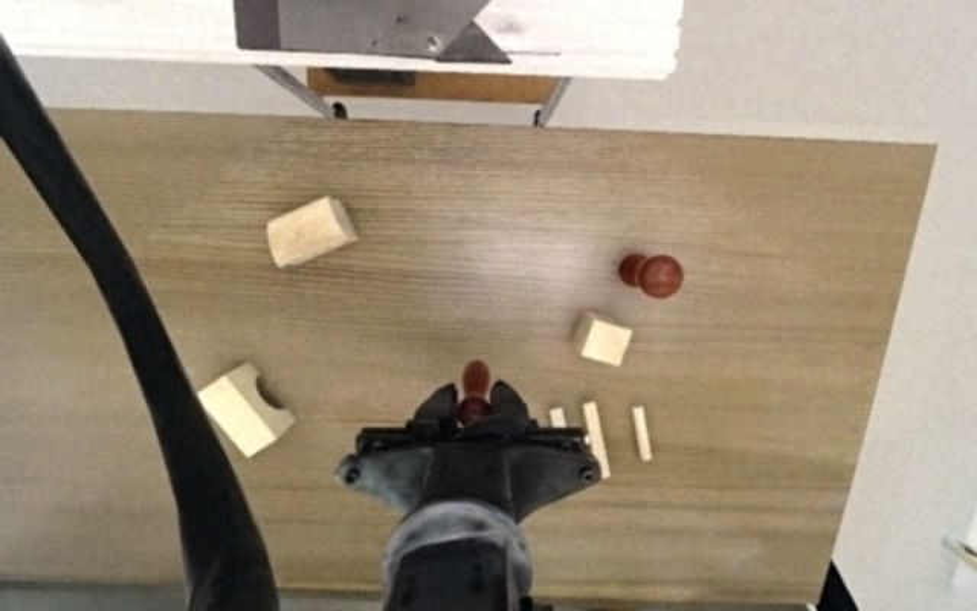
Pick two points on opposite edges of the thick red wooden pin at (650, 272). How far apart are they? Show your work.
Physical span ≈ 2.5 cm
Opposite edges: (649, 296), (652, 256)
Apparent span = √((652 − 649)² + (296 − 256)²) = 40 px
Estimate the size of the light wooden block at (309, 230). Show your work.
Physical span ≈ 5.5 cm
Opposite edges: (270, 248), (347, 215)
Apparent span = √((347 − 270)² + (248 − 215)²) = 84 px
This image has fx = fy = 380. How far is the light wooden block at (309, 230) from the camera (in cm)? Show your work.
Distance from the camera = focal length × physical span / apparent span = 380 × 5.5 / 84 = 24.9 cm
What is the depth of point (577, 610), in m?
0.352
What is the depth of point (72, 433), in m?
0.315
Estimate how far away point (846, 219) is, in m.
0.284
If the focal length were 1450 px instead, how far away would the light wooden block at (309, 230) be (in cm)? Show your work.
Distance from the camera = focal length × physical span / apparent span = 1450 × 5.5 / 84 = 94.9 cm
